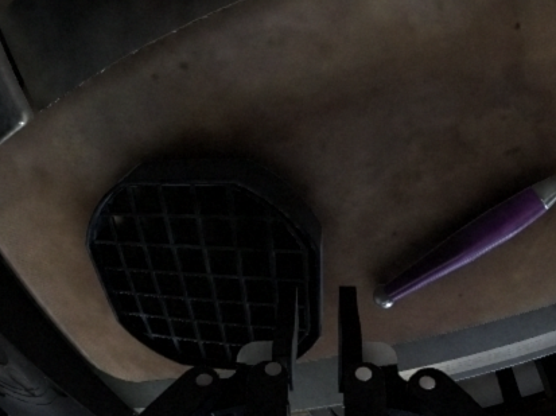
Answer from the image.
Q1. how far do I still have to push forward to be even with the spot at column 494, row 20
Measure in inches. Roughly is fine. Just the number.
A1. 1

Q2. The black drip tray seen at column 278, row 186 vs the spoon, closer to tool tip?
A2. black drip tray

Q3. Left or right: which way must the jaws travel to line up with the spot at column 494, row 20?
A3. right

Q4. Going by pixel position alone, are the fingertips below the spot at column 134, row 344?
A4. No.

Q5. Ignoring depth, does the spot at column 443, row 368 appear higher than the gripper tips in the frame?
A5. No.

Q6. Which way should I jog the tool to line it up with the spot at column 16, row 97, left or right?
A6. left

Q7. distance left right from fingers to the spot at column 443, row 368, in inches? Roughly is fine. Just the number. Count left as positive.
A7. -3

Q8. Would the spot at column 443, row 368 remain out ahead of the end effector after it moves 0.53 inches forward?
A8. Yes.

